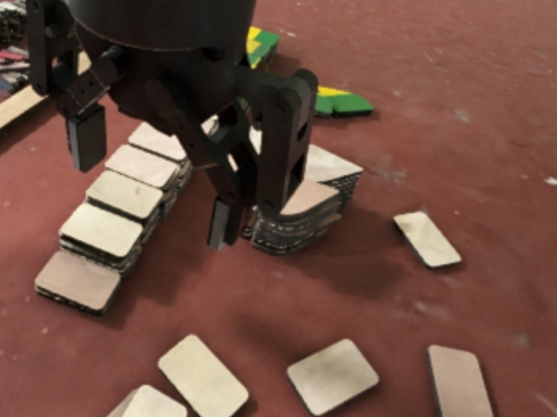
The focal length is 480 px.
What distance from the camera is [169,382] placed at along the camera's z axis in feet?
0.902

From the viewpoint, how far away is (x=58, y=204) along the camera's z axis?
0.338m

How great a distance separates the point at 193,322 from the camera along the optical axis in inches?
11.97

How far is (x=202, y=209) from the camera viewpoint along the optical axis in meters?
0.368

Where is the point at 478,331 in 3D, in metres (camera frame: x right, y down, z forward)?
(0.122, 0.076, 0.351)

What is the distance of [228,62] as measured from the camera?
176 mm

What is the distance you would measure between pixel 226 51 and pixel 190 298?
187mm

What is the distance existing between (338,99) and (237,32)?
1.090 feet

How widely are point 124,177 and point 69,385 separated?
13.9 cm

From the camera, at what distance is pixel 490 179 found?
18.36 inches

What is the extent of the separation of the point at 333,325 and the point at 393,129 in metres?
0.235

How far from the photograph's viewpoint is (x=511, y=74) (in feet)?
2.023

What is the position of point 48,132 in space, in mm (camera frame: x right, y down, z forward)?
(-202, -65, 386)

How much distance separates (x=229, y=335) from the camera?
0.305 m

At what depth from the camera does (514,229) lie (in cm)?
42.6

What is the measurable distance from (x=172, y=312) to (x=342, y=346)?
0.105 meters

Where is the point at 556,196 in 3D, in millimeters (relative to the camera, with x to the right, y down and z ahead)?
(230, -14, 467)

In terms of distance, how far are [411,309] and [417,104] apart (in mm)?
259
